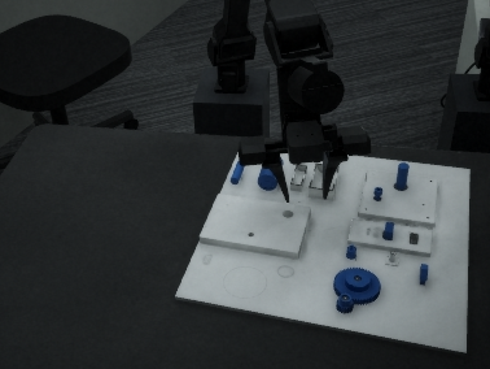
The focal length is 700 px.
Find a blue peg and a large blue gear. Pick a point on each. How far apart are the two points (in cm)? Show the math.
Blue peg: pixel (403, 168), depth ~ 108.2 cm
Large blue gear: pixel (367, 292), depth ~ 94.4 cm
Gap in the image plane ~ 19.6 cm
Depth gap = 108.2 - 94.4 = 13.8 cm
Distance = sqrt(gap in the image plane**2 + depth gap**2) = sqrt(19.6**2 + 13.8**2) = 24.0 cm
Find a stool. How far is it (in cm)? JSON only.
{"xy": [84, 59], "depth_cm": 215.9}
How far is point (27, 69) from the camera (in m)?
2.140
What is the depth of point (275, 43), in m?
0.938
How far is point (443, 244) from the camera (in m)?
1.015
